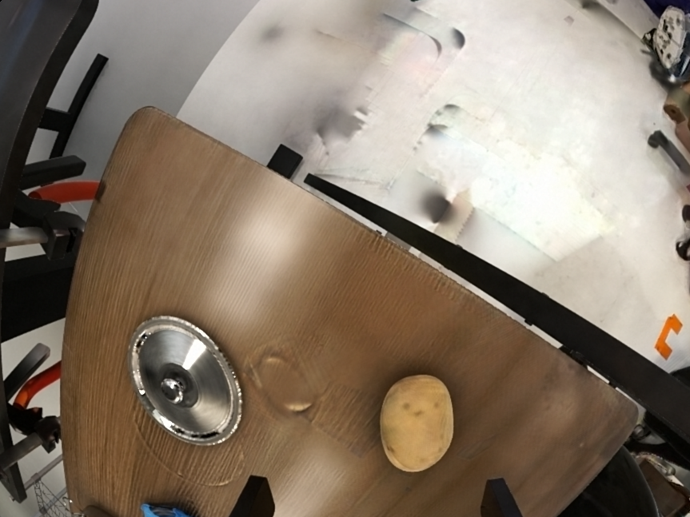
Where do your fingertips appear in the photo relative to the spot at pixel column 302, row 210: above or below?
below
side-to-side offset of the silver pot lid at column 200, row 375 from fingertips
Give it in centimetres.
left by 11.7 centimeters
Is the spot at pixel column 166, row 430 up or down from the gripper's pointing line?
down
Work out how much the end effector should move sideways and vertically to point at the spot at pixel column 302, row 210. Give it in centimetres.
left by 4.2 centimeters, up by 11.1 centimeters
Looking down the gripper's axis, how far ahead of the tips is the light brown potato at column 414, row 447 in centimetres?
3.4 centimeters
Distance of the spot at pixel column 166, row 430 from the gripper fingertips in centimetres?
17.6 centimeters
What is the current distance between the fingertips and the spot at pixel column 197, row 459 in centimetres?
16.9 centimeters
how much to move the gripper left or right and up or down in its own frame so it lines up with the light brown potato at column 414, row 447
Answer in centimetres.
right by 1.8 centimeters, down by 1.0 centimeters
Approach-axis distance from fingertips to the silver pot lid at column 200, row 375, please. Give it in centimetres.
6.3 centimeters
